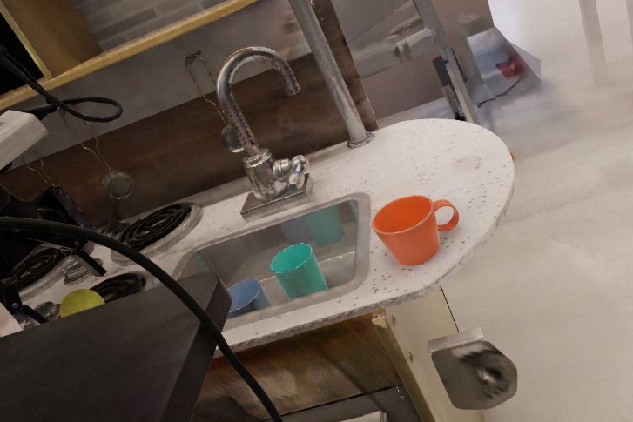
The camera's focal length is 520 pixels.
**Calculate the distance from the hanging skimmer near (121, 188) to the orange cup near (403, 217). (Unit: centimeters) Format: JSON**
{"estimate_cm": 48.1}

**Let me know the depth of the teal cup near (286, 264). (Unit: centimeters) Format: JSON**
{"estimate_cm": 57.5}

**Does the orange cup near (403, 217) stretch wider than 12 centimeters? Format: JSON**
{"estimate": false}

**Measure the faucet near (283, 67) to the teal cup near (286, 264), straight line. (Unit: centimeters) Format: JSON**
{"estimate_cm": 24.0}

